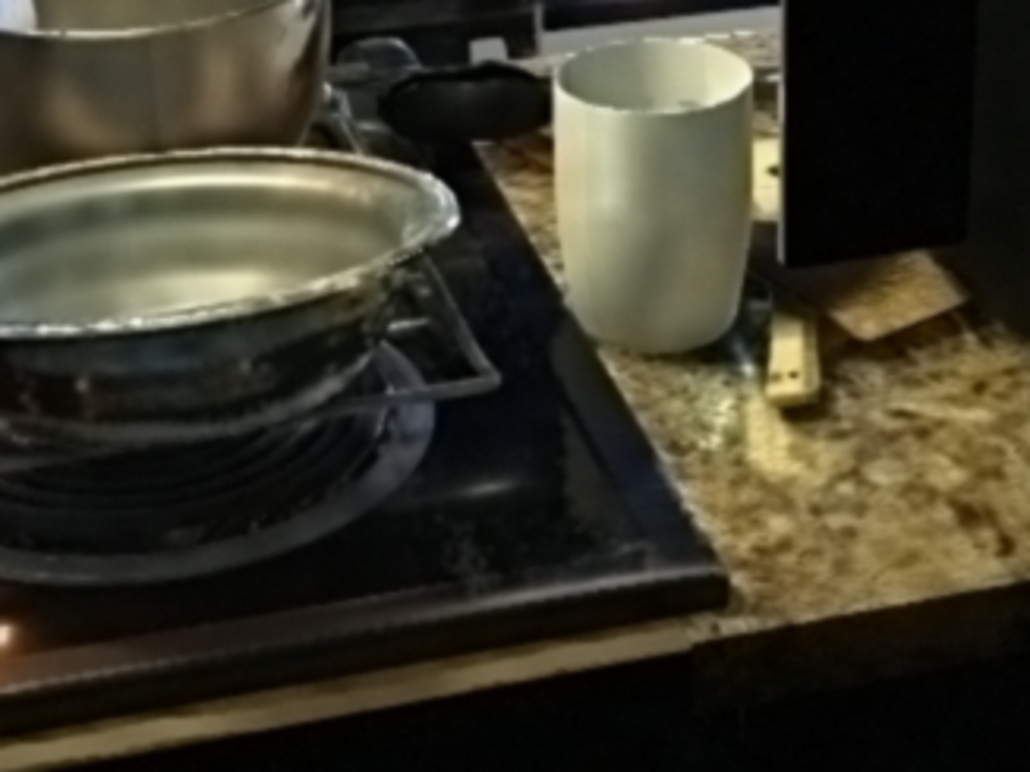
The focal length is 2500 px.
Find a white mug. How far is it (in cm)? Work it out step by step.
Position in the image: (688, 127)
Edges: (653, 38), (653, 352)
Apparent size = 352 - 38 = 314 px
Physical size ≈ 14.7 cm
Depth = focal length * physical size / apparent size = 2500 * 14.7 / 314 = 117.0 cm
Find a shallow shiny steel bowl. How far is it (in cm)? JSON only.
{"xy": [228, 269], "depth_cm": 108.8}
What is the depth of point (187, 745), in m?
0.886
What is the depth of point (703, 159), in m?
1.093
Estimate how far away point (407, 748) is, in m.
0.916
